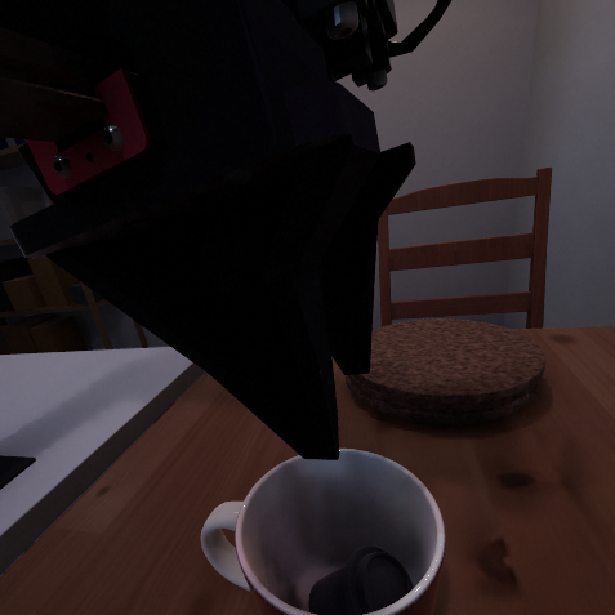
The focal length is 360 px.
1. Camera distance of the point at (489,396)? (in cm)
29.5 cm.
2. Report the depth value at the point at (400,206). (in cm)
101.9 cm.
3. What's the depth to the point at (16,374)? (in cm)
49.6 cm.
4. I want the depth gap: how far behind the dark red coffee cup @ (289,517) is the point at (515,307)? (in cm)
82.2 cm.
